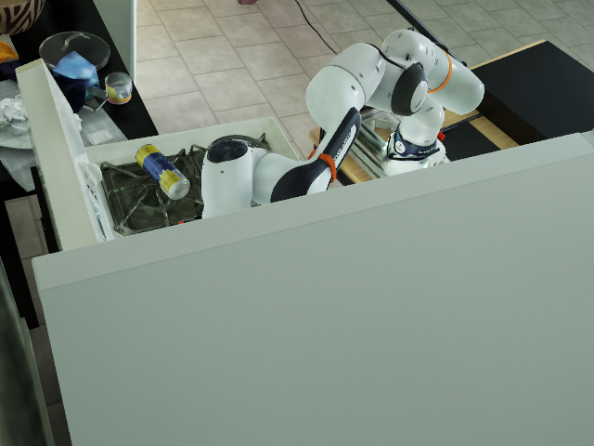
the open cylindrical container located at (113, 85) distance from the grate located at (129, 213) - 2.3 ft.
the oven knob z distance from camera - 3.8 ft.
